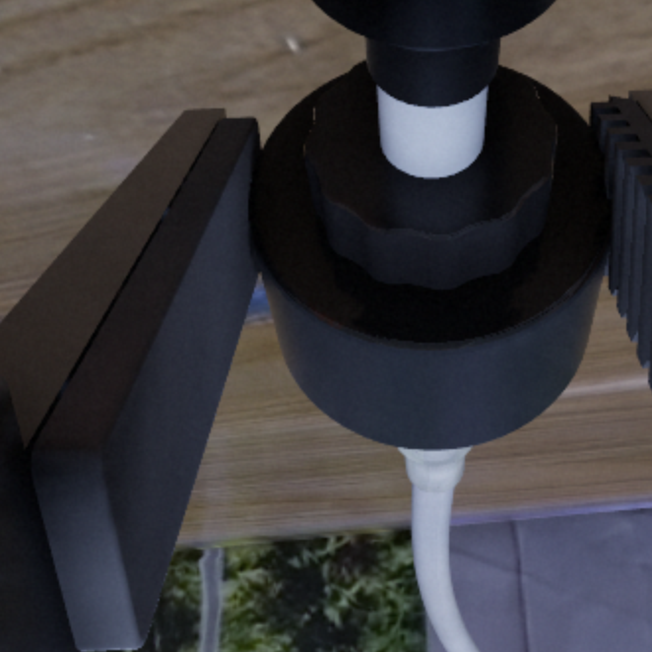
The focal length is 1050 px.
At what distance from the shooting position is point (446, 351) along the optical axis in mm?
77

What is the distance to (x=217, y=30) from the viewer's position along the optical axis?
191 mm

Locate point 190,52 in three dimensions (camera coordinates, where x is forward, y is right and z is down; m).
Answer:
(0.197, -0.025, -0.050)

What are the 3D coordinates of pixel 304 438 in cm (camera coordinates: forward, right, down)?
(40.1, -0.8, 4.3)

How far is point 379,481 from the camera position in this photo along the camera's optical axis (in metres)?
0.455

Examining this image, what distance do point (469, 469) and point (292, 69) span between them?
27.1cm

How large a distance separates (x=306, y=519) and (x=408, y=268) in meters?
0.448

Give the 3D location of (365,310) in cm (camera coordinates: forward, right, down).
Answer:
(8.0, 0.3, -0.1)

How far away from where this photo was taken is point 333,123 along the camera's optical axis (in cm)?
8.1

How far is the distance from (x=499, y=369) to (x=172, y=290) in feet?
0.102

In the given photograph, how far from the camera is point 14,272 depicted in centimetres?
27.8

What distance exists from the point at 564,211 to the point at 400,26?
1.15 inches

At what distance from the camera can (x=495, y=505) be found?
493 millimetres

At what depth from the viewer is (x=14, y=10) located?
18.8 cm

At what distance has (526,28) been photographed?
188 mm

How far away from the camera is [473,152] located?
77 millimetres

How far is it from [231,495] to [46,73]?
0.298 metres
